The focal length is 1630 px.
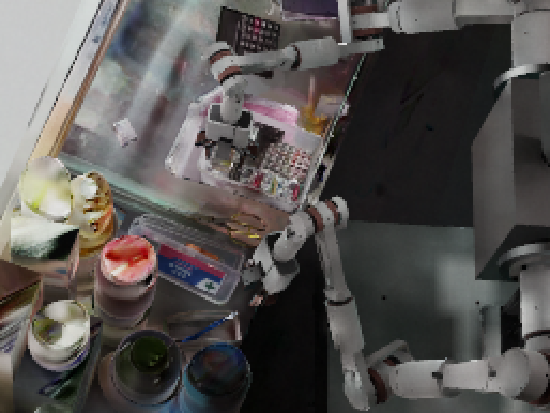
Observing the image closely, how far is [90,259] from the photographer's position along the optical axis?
10.191ft

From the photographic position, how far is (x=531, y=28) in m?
2.892

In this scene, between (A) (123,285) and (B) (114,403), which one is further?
(B) (114,403)

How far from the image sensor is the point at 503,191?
9.105 ft

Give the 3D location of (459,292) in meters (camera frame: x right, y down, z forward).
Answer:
(0.423, 0.196, 3.743)

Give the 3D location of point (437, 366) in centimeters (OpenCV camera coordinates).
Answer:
(28.0, 27.6, 279.4)

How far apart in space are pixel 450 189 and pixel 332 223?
1.497 metres

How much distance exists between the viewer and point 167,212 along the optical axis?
10.989 feet

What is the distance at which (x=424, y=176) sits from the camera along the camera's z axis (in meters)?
4.281

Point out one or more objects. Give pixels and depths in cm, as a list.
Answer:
- dark jar [159, 364]: 296.4 cm
- labelled case [217, 274]: 328.2 cm

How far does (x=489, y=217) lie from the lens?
2.866m

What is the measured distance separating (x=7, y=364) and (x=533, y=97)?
1.014 m

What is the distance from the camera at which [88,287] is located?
10.659 feet

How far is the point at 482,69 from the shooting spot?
442.4 cm

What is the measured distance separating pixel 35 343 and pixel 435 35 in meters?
1.965

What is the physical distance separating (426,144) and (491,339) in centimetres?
78.3
